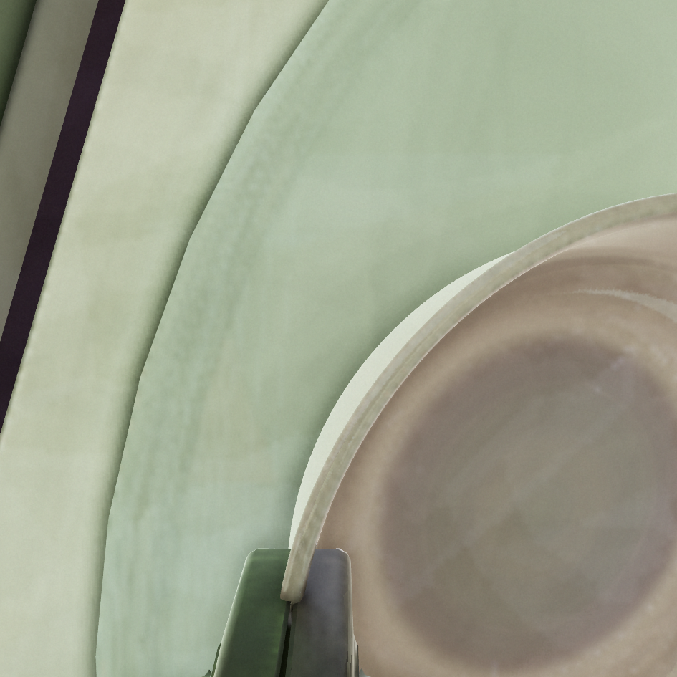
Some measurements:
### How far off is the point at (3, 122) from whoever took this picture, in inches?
5.9 inches

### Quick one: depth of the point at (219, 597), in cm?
14.1 centimeters

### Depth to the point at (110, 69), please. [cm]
12.2 centimeters

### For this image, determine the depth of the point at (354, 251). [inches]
5.6 inches

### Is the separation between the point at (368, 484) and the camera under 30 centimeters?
yep

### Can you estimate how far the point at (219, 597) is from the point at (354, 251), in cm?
6.0 centimeters

